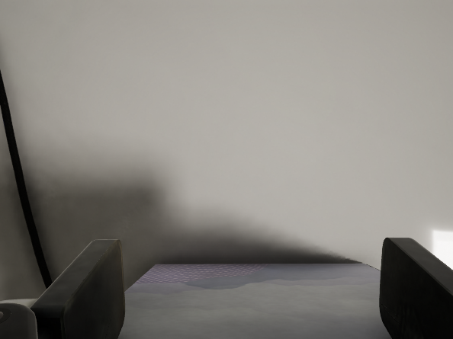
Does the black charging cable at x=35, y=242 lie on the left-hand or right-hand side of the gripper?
Left
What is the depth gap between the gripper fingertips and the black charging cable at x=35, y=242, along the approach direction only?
0.103 meters
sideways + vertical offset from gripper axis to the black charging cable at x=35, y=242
0.108 meters to the left and 0.027 meters down
